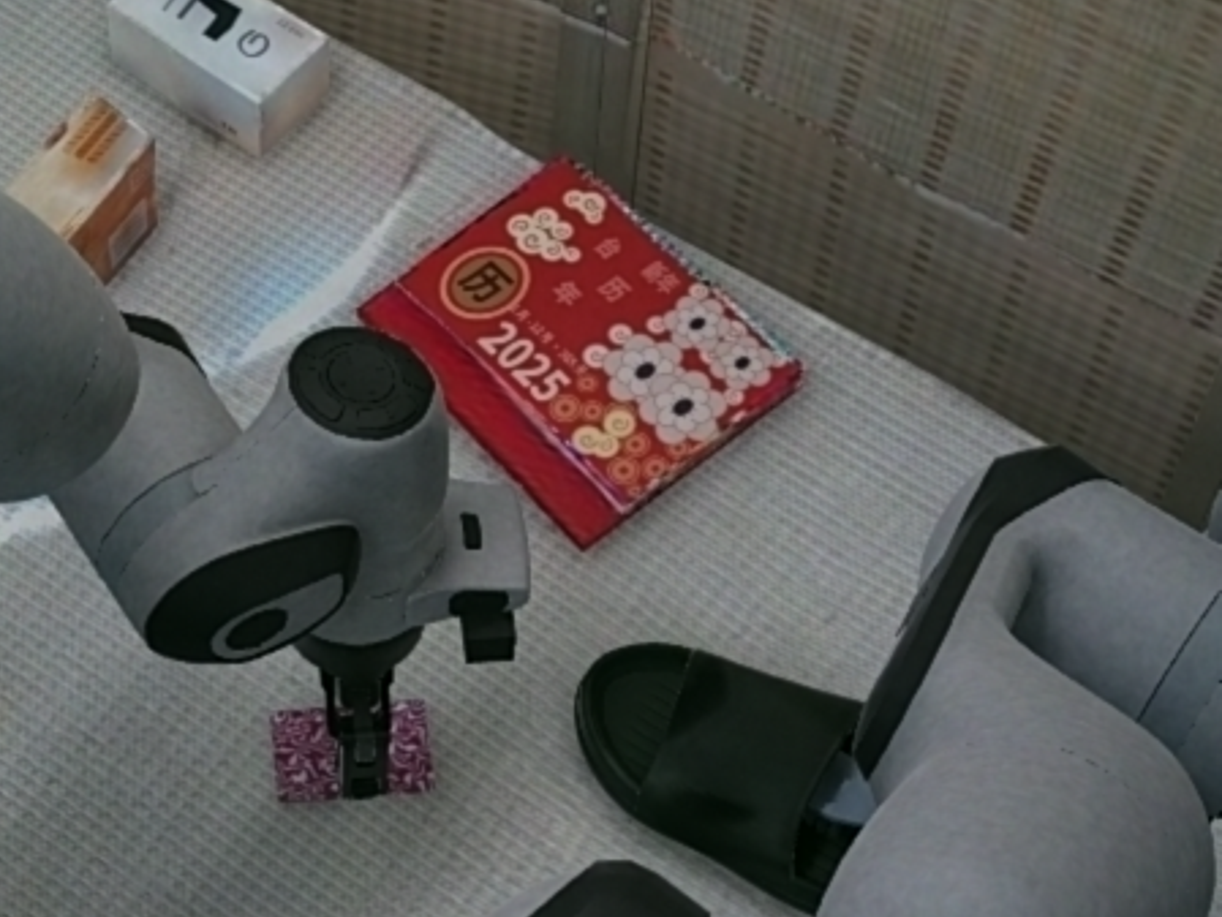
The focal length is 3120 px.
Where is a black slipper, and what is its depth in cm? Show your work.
Pixel: (651, 741)
Edges: (677, 843), (762, 672)
Size in the image = sqrt((762 - 677)**2 + (843 - 672)**2) = 191 px
Actual size ~ 10.5 cm
Distance = focal length * actual size / size in the image = 3120 * 10.5 / 191 = 171.5 cm
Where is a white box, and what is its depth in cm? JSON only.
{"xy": [200, 66], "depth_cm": 196.8}
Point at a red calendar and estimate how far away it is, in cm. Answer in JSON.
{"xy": [537, 338], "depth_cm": 189.8}
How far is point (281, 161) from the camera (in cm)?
199.6
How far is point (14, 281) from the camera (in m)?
1.182
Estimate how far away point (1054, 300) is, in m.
2.095
